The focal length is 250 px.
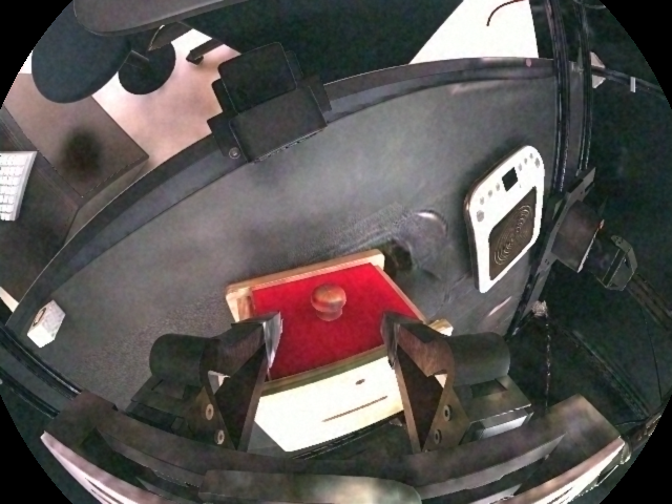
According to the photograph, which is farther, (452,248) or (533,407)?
(533,407)

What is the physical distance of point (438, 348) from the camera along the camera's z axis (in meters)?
0.067

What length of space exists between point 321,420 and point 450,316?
0.305 meters

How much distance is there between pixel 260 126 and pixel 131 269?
159 millimetres

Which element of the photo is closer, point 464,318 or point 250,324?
point 250,324

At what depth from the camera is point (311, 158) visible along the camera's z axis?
6.80 inches

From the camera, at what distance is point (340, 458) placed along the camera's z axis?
1.805ft

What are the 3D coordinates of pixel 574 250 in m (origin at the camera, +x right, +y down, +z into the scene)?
(0.439, -0.003, 0.314)

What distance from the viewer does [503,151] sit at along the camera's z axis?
240mm

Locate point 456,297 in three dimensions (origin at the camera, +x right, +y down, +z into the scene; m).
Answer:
(0.189, 0.072, 0.361)

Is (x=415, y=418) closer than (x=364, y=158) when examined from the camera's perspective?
Yes

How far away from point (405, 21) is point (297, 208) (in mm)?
410

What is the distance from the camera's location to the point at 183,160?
0.470 feet

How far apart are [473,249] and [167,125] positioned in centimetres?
93.6

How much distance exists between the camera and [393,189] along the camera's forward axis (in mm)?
213

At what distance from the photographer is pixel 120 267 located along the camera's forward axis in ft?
0.500

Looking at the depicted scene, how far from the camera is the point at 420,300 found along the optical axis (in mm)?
322

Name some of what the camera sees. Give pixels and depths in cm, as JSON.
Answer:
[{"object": "white block", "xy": [57, 310], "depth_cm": 12.9}]
